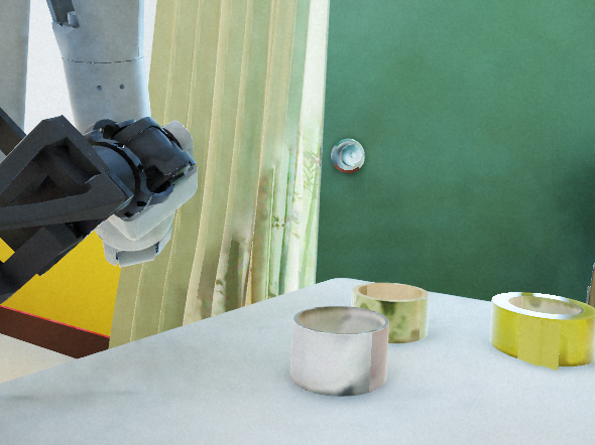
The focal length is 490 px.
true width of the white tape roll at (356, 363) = 0.081 meters.
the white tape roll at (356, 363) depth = 0.397 meters.
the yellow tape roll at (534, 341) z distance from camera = 0.483 meters.
